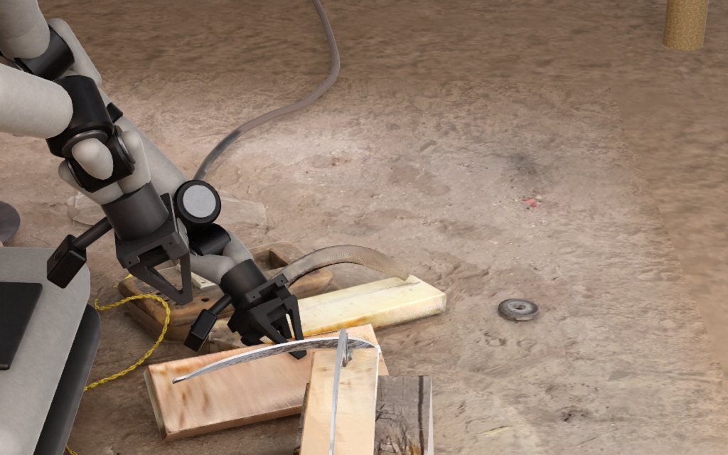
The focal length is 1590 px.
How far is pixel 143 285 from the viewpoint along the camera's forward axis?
2239mm

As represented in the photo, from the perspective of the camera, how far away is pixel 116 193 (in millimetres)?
1579

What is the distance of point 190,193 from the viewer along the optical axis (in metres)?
2.063

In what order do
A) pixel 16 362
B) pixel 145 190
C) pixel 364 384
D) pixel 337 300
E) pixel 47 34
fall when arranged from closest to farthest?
pixel 145 190, pixel 16 362, pixel 364 384, pixel 47 34, pixel 337 300

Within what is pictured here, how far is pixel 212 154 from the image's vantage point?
2739mm

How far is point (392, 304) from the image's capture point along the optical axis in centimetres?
224.9

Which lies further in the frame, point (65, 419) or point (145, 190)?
point (65, 419)

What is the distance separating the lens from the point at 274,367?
2.017 m

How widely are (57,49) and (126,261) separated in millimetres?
522

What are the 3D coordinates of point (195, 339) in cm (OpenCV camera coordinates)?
(-21.2, 14.1, 200.1)

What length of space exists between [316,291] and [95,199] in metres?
0.745

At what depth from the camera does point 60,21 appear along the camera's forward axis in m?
2.035

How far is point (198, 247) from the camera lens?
6.812 feet

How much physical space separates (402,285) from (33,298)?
63.2cm

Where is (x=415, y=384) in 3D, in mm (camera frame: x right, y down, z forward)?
(62, 190, 1912)

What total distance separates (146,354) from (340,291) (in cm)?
31.7

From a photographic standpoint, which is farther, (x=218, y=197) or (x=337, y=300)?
(x=337, y=300)
